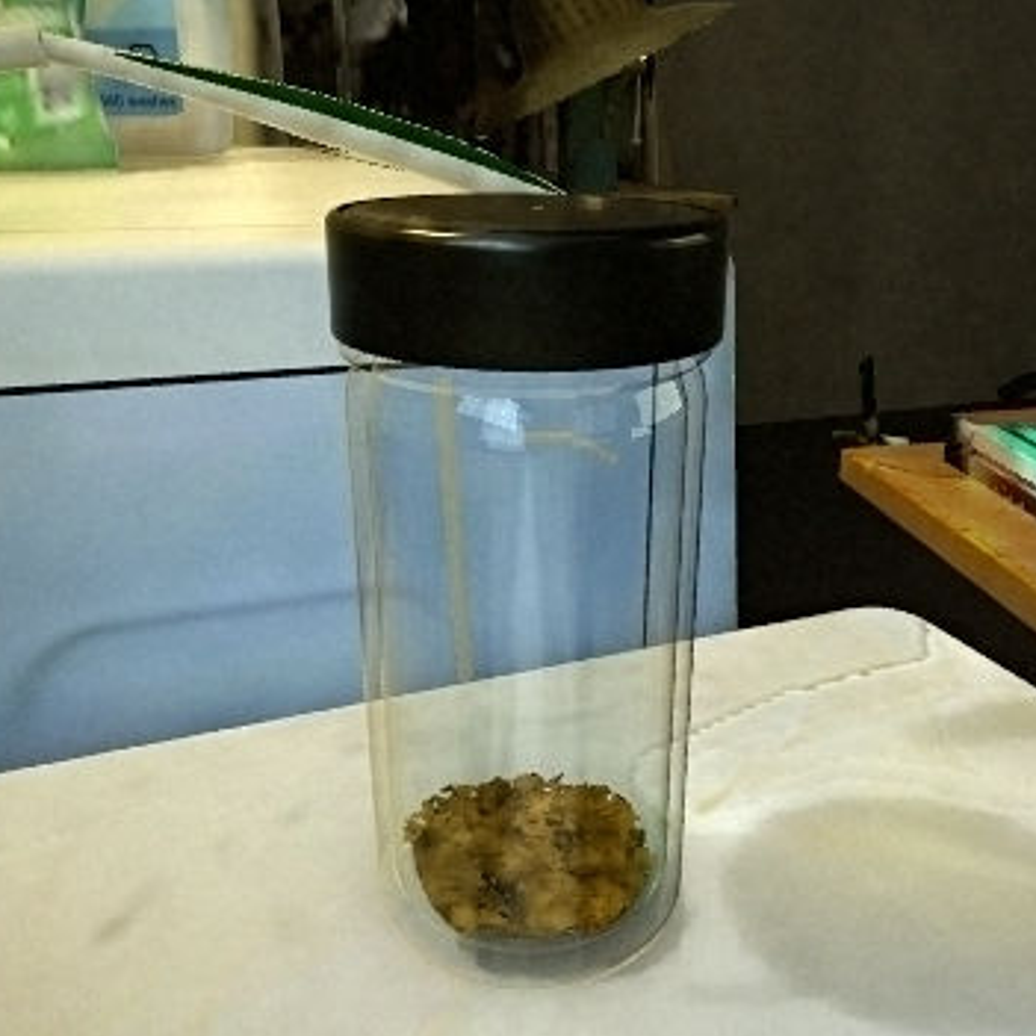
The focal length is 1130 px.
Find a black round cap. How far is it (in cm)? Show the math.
Location: (665, 267)
Edge pixels: (328, 281), (725, 281)
Size in the image = 725 - 328 = 397 px
Physical size ≈ 4.6 cm
Distance = focal length · physical size / size in the image = 1130 · 4.6 / 397 = 13.1 cm
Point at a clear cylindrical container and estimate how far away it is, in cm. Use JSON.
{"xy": [579, 574], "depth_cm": 13.3}
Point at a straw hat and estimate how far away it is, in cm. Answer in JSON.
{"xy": [577, 19], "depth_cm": 142.8}
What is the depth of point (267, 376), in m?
0.304
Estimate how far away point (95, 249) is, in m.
0.283
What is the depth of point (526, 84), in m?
1.457
